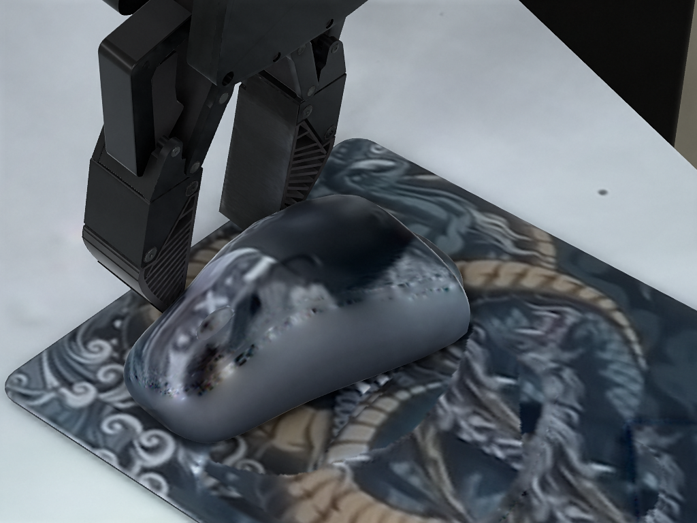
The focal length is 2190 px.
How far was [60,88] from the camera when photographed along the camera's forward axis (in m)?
0.86

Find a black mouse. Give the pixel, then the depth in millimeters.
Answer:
(274,322), 711 millimeters

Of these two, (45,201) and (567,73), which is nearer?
(45,201)

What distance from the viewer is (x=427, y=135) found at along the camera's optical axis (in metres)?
0.84

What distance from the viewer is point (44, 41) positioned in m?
0.89

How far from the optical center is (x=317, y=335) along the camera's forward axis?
0.71m

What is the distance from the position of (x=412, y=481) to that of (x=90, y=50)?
10.67 inches

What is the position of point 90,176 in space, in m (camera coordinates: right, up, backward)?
(-0.082, 0.027, -0.697)

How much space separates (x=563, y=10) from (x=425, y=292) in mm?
470

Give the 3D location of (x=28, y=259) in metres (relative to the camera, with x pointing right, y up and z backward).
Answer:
(-0.115, 0.001, -0.786)

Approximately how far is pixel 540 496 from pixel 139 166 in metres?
0.17

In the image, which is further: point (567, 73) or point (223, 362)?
point (567, 73)

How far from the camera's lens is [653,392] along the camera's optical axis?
73.4cm

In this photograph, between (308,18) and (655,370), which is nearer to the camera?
(308,18)

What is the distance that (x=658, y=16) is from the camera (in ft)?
4.01

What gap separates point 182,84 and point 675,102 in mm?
644

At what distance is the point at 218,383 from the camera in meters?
0.70

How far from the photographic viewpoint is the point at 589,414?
2.381 feet
